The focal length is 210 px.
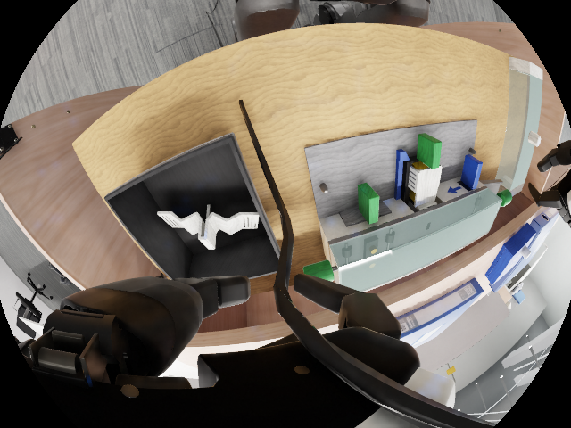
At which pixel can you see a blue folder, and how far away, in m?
(424,322), 0.230 m

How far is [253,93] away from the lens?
16.4 centimetres

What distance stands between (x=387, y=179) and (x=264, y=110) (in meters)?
0.17

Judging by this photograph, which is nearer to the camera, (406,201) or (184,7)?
(406,201)

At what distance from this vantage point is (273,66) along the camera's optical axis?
15.1 cm

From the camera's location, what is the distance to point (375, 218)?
0.711ft

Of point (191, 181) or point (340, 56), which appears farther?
point (191, 181)

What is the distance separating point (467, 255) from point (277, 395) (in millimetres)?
345

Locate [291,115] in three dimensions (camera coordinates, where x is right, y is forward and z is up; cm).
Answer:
(0.6, 18.1, 9.4)

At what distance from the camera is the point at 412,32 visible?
0.13 metres

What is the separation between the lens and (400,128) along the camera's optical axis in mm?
195

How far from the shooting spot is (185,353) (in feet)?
0.83

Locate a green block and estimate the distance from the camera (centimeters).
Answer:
(356, 214), 24.1 centimeters

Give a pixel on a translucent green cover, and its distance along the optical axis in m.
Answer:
(456, 221), 0.188 m

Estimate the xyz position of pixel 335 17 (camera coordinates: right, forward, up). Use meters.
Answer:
(0.135, 0.366, 0.537)

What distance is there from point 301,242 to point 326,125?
0.519 ft

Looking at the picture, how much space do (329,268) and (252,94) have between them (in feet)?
0.59

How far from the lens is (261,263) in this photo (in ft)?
0.75

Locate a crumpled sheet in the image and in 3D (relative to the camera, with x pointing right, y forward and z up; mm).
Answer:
(242, 218), at (-44, 208, -5)

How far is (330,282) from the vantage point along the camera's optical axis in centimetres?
11.7
